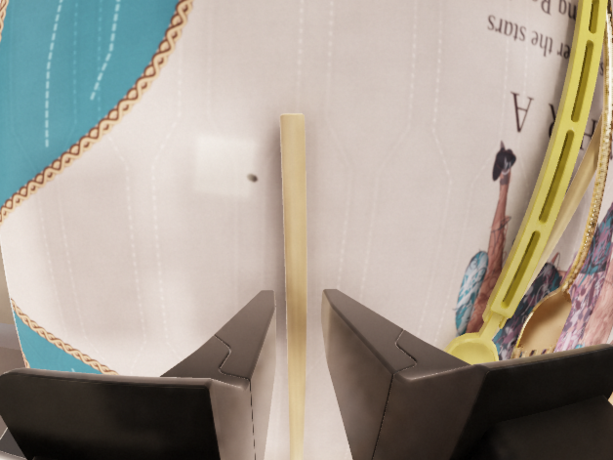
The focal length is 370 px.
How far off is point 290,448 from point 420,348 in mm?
100

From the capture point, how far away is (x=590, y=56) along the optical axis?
9.1 centimetres

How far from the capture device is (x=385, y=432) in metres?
0.059

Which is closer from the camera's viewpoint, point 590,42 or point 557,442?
point 557,442

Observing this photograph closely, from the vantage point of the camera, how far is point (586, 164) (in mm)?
108

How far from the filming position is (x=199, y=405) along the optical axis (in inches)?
1.27

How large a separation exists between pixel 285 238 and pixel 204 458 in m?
0.073

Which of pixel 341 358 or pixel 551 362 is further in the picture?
pixel 341 358

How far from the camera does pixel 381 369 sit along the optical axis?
62mm

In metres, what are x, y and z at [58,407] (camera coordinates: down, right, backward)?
(0.019, -0.027, -0.031)

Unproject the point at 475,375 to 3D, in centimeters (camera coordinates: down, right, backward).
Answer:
(1.5, 1.9, -3.6)

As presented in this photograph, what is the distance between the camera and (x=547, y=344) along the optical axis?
0.433ft

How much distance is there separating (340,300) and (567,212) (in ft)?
0.296

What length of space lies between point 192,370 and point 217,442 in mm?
24

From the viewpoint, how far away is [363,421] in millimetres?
70

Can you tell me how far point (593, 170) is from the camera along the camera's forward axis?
0.107 m

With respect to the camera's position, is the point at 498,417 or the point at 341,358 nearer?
the point at 498,417

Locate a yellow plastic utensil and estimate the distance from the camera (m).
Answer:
(459, 348), 0.126 m
